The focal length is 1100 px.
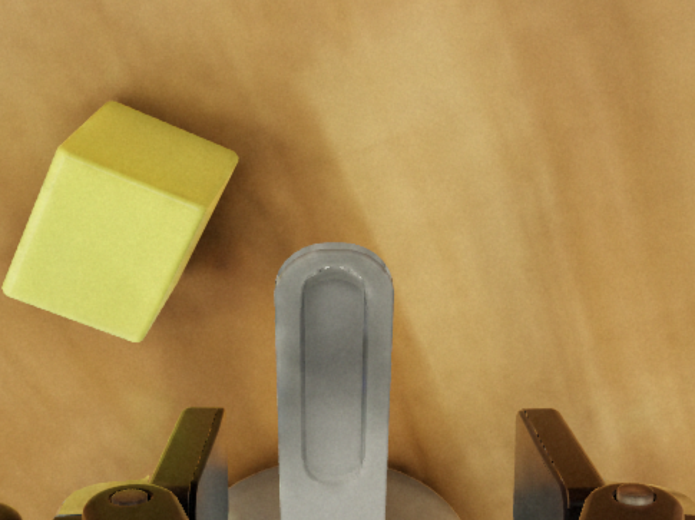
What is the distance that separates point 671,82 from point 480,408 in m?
0.090

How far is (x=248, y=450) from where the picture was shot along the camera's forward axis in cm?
26.8

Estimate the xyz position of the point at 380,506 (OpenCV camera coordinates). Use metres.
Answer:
(0.006, 0.045, 0.199)

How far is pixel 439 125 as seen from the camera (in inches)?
8.76

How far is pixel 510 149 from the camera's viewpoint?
0.226 m

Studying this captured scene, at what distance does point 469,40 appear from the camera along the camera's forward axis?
213 millimetres

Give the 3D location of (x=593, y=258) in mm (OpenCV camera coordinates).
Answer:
(54, 0, 241)

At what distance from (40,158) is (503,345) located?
0.111 meters

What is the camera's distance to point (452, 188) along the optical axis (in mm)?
230

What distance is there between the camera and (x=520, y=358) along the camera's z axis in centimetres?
25.5

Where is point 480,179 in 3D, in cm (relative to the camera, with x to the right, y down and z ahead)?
(2.8, -1.7, 22.9)

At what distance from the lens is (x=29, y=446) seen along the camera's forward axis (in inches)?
10.43

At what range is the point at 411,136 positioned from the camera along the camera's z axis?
0.734 ft

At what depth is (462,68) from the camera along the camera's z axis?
21.6cm

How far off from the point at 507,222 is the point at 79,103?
9.2 cm
